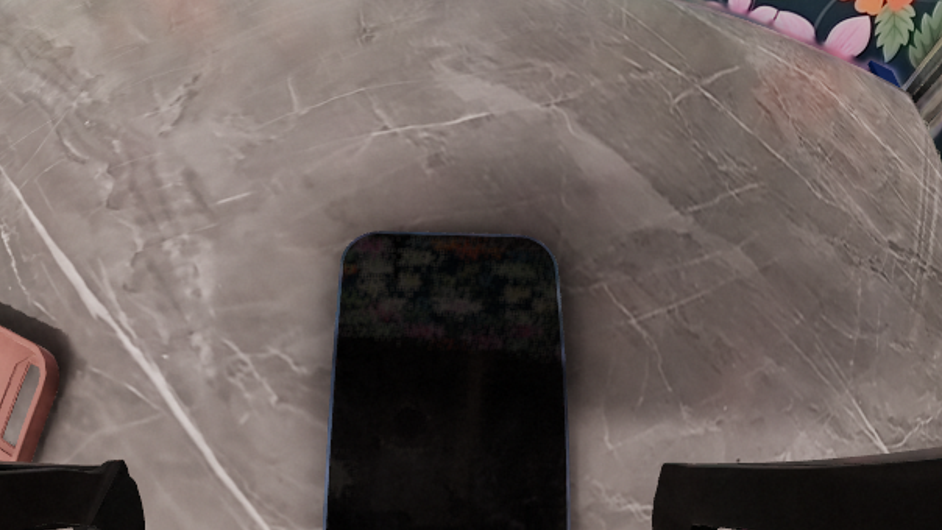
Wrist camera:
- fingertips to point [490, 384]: Right by 2.8 centimetres, up by 0.6 centimetres, forward by 7.3 centimetres.
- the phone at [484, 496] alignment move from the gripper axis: Right by 2.5 centimetres, down by 2.4 centimetres.
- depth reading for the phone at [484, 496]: 14.3 centimetres.
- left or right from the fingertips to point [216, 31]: Left.
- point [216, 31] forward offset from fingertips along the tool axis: 16.5 centimetres.
